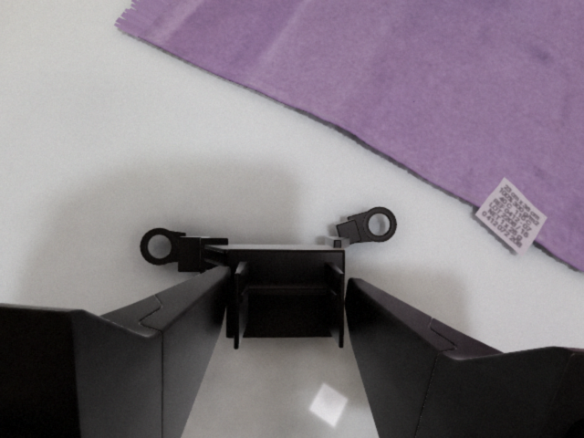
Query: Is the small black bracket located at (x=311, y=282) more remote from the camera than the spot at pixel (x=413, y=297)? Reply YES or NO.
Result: NO
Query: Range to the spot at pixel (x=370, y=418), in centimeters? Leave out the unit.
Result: 12.9
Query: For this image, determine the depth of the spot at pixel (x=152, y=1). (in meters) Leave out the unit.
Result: 0.181
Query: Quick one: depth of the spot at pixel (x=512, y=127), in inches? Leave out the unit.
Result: 6.6
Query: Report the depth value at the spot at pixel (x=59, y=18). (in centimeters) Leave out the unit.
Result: 18.1
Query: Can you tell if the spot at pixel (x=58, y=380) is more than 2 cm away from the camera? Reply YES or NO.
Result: YES
